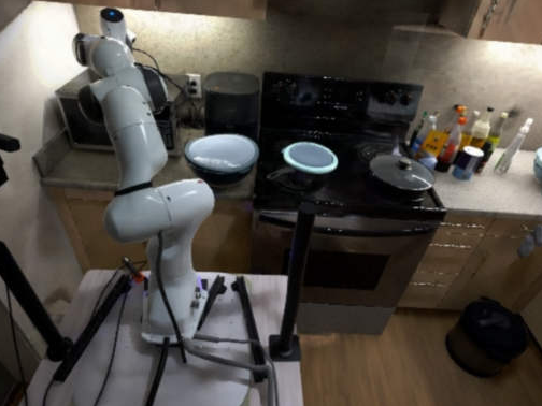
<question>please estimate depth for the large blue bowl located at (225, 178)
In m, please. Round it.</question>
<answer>1.3 meters</answer>
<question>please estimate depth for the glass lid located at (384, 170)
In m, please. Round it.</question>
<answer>1.4 meters</answer>
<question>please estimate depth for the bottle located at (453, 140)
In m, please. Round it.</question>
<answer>1.6 meters</answer>
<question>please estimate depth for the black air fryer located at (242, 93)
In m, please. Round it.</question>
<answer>1.5 meters</answer>
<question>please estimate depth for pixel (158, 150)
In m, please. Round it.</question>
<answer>0.8 meters</answer>
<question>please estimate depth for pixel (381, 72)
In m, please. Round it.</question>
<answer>1.7 meters</answer>
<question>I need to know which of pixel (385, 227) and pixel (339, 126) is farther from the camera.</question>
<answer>pixel (339, 126)</answer>
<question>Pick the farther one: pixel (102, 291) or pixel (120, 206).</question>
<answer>pixel (102, 291)</answer>
